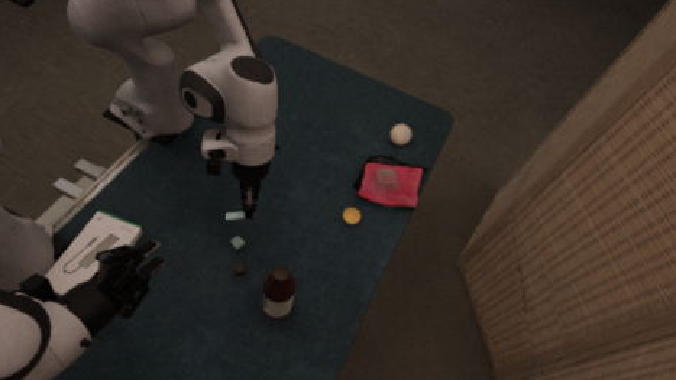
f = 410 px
Query: Of the spot at pixel (126, 52) and the spot at pixel (381, 320), which one is farther from the camera? Format: JSON
Result: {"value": "spot at pixel (381, 320)"}
Query: Can you tell how far the spot at pixel (155, 126) is from the camera? Measure in millimeters. Format: JSON
Result: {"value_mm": 1098}
Query: In this image, which is closer: the spot at pixel (41, 205) or the brown bottle near (274, 302)? Format: JSON
Result: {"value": "brown bottle near (274, 302)"}
